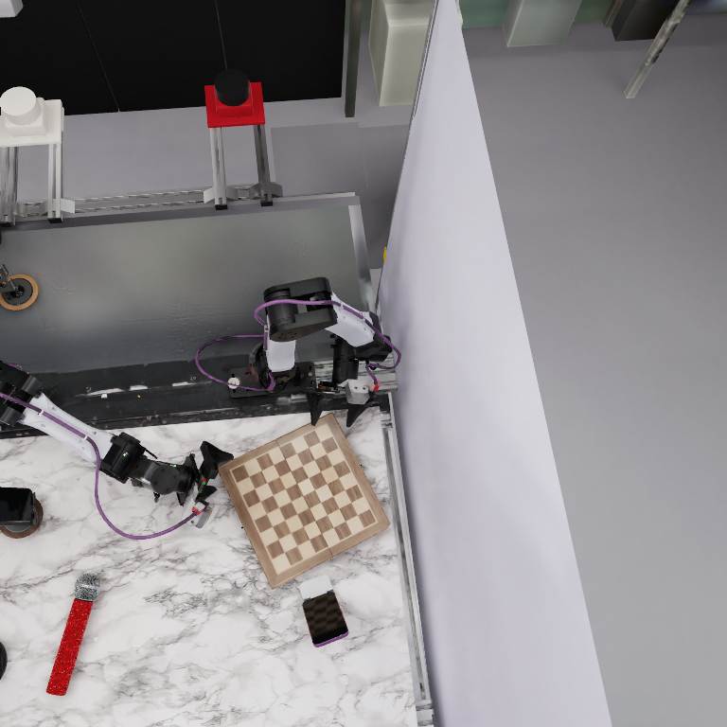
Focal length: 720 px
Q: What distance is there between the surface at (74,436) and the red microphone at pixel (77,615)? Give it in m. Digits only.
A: 0.41
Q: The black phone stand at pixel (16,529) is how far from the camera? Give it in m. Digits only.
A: 1.54
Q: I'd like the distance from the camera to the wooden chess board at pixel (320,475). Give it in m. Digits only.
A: 1.61
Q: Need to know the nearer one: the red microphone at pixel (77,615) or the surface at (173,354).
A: red microphone at pixel (77,615)
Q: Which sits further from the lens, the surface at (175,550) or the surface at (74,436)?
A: surface at (175,550)
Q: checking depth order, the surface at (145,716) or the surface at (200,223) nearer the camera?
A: surface at (145,716)
